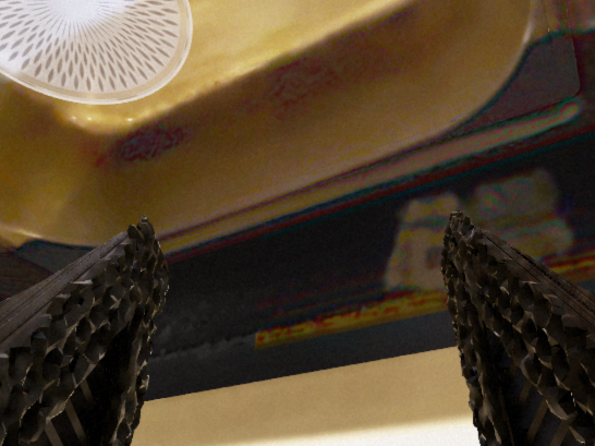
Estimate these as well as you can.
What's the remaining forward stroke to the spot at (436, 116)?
roughly 12.0 in
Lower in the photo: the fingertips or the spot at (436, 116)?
the fingertips
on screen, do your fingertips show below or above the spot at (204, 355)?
above
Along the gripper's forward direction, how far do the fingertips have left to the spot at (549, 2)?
roughly 9.6 in
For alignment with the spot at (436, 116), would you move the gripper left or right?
right
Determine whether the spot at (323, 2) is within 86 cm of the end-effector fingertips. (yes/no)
yes
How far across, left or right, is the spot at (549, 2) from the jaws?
6.1 in to the right
